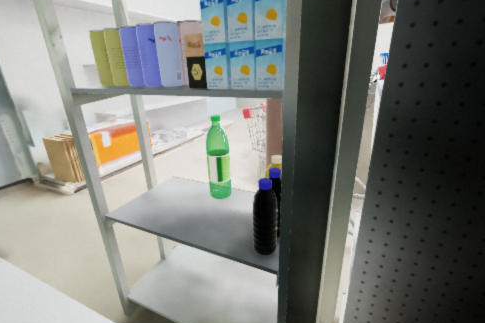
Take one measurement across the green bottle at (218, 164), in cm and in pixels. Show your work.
Actual size ≈ 28.0 cm
Endpoints: (216, 121), (220, 198)
Size in pixels = sqrt((220 - 216)^2 + (198 - 121)^2) = 77 px
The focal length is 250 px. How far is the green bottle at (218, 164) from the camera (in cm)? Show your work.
Distance = focal length * actual size / size in pixels = 250 * 28.0 / 77 = 90.9 cm
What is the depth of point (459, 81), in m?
0.326
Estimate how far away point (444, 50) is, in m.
0.322
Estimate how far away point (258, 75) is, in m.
0.464
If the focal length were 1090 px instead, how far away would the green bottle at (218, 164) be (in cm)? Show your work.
Distance = focal length * actual size / size in pixels = 1090 * 28.0 / 77 = 396.4 cm
